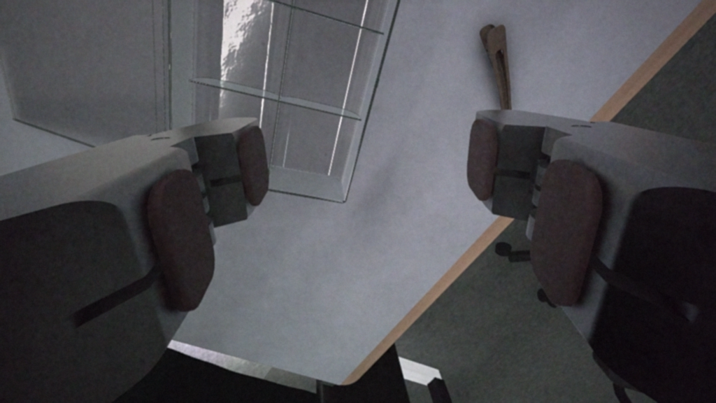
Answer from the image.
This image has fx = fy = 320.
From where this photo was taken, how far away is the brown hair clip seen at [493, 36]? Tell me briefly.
Roughly 8.8 inches from the viewpoint.
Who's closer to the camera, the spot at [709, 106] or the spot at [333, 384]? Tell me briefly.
The closer one is the spot at [333, 384].
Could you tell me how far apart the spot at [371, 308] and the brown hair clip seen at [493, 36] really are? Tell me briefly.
Somewhere around 11.4 inches.
